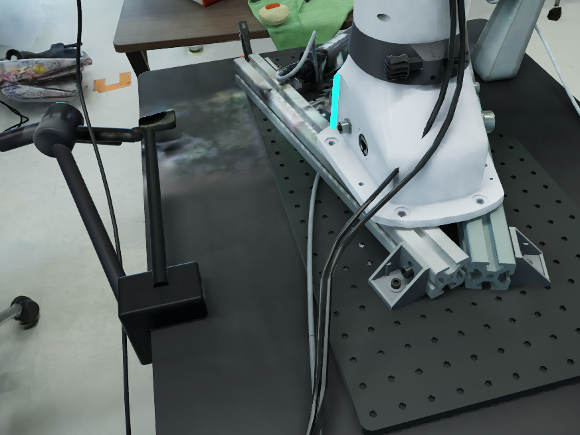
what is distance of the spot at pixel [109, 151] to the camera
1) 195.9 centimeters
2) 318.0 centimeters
1) 195.9 centimeters
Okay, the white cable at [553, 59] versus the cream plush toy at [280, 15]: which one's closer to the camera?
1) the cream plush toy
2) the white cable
2) the white cable
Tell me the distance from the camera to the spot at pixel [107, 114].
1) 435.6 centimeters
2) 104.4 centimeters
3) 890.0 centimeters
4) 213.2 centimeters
4) 213.2 centimeters
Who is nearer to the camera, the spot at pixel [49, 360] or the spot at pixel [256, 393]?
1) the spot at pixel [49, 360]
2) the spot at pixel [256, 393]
2) the spot at pixel [256, 393]
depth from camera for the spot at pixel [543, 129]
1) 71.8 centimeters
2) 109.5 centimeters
1) 71.8 centimeters
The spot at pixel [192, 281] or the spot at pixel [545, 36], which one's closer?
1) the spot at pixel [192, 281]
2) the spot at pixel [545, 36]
1) the spot at pixel [192, 281]
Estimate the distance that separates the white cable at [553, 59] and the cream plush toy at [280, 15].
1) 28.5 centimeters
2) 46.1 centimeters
2) 46.1 centimeters
